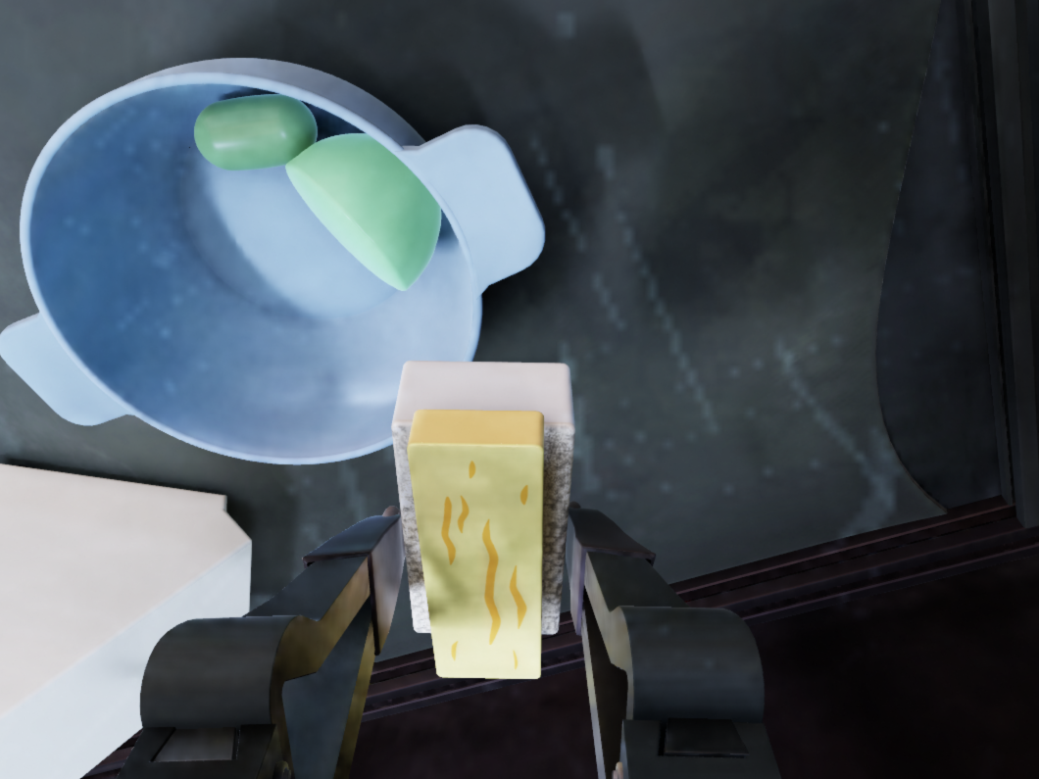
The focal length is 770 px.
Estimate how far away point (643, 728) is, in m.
0.11
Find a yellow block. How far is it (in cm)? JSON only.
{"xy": [505, 419], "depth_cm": 14.3}
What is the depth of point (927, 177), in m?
0.24
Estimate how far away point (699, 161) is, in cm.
24.0
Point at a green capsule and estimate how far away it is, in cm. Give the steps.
Location: (224, 135)
Edges: (195, 139), (316, 125)
Apparent size = sqrt((316 - 195)**2 + (139 - 125)**2) = 122 px
Physical size ~ 3.3 cm
Depth = focal length * physical size / apparent size = 770 * 3.3 / 122 = 20.8 cm
